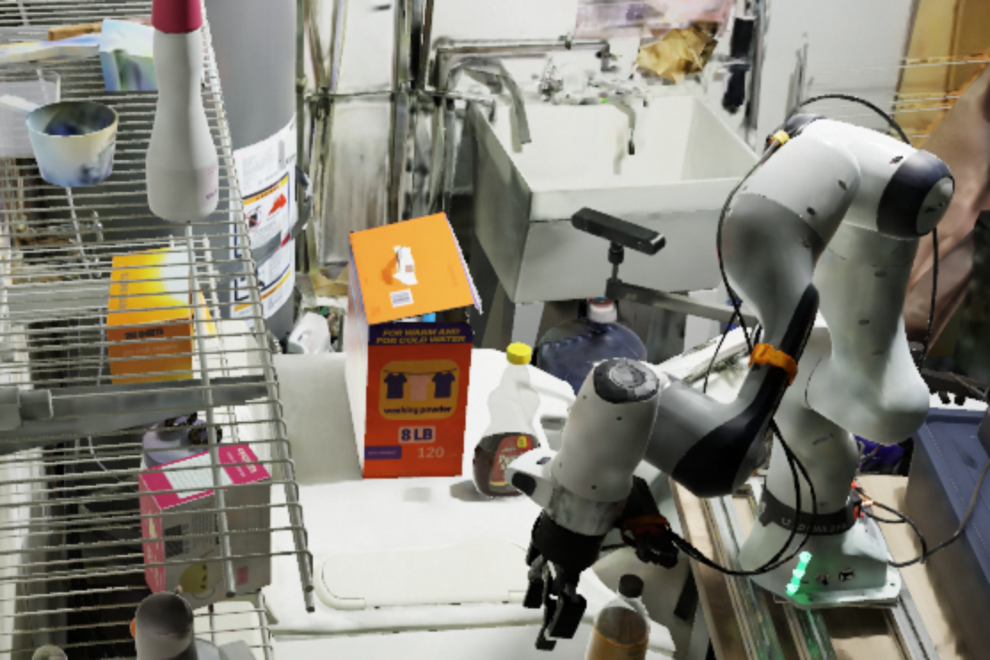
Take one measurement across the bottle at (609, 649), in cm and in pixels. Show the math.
Actual span ≈ 6.9 cm
Endpoints: (588, 644), (644, 658)
Apparent span = sqrt((644 - 588)^2 + (658 - 644)^2) = 58 px
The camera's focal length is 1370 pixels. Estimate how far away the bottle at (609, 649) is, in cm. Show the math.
Depth = focal length * actual span / apparent span = 1370 * 6.9 / 58 = 163.0 cm
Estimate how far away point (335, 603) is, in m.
1.850
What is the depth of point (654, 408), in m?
1.391
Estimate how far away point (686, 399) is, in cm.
144.4
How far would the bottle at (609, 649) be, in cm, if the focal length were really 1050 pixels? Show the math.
Depth = focal length * actual span / apparent span = 1050 * 6.9 / 58 = 124.9 cm
